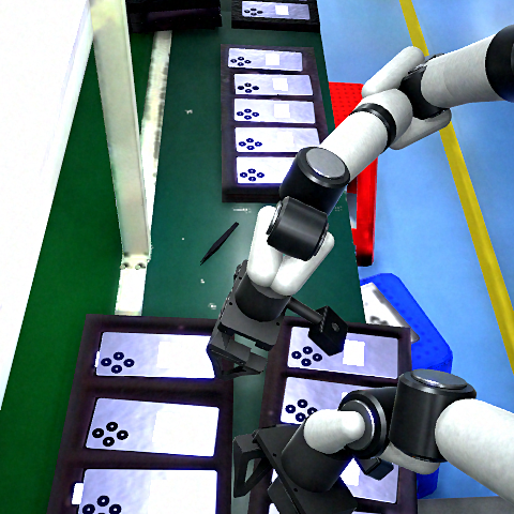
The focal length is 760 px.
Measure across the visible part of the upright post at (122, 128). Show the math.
True size ≈ 4.4 cm
Opposite edges: (106, 130), (139, 127)
Size in the image = √((139 - 106)² + (130 - 127)²) = 33 px
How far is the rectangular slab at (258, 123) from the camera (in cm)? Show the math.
True size ≈ 20.5 cm
Opposite edges: (221, 123), (326, 123)
Size in the image = 326 - 221 = 105 px
Distance = focal length · true size / size in the image = 760 · 20.5 / 105 = 148.4 cm
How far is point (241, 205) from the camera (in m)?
1.35
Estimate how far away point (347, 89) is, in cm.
223.0
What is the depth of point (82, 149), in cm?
141.4
